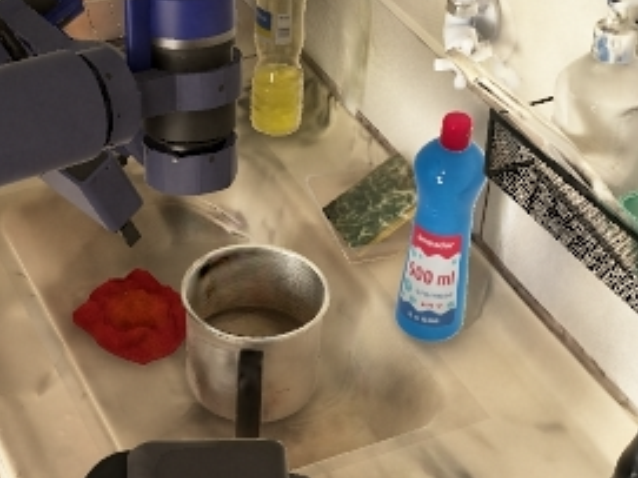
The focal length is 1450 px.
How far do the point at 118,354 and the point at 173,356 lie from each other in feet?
0.195

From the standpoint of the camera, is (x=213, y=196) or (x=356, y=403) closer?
(x=356, y=403)

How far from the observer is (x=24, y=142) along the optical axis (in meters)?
0.865

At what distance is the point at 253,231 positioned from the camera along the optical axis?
1.721m

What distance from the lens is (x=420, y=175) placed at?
1.368 m

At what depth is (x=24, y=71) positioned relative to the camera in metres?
0.879

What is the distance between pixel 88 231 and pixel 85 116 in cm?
79.3

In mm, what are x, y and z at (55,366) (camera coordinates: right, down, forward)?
(-260, 126, 1420)

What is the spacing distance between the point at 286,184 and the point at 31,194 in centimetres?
29.2

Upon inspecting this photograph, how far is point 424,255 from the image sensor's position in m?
1.420

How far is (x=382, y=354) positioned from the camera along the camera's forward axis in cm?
151.1

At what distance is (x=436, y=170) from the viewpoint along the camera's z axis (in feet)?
4.450

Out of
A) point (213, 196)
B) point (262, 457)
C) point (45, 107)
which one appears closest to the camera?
point (45, 107)

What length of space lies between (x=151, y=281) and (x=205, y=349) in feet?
0.680

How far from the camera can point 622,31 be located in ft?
3.734

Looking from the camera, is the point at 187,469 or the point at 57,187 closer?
the point at 187,469

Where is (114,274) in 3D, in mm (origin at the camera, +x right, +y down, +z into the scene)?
(-239, 42, 1684)
